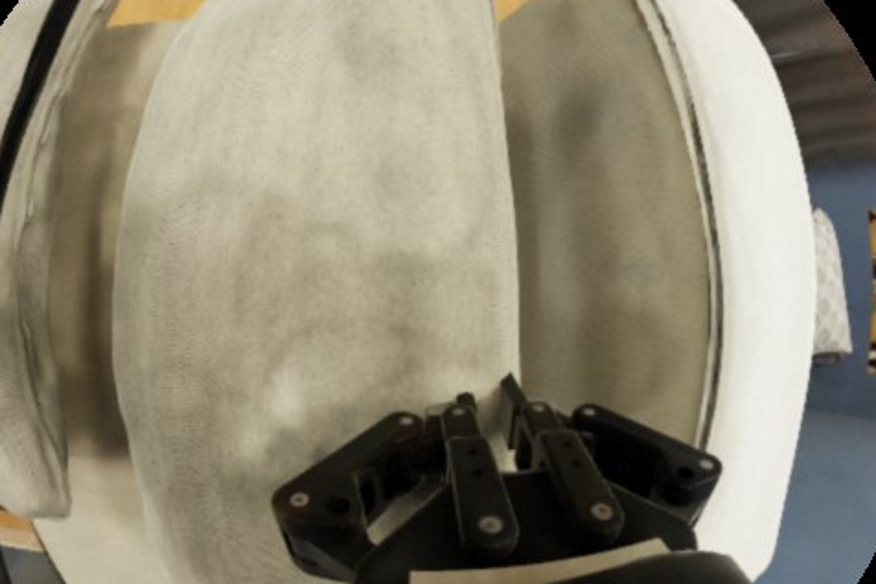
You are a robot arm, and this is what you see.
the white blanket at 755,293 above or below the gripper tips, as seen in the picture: above
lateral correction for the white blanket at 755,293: 11 in to the right
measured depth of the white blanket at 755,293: 8 in
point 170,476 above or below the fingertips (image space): below
